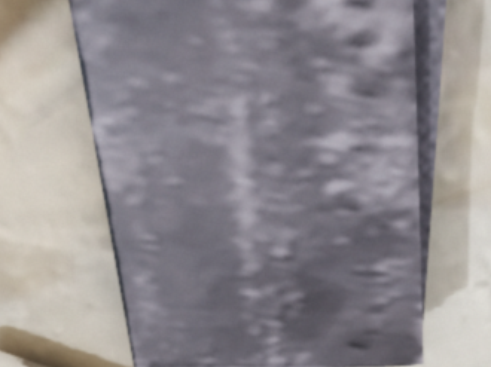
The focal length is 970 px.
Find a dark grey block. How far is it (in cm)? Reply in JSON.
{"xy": [295, 238], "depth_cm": 20.3}
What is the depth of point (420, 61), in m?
0.180
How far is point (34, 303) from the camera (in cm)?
23.3
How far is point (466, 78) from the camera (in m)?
0.195
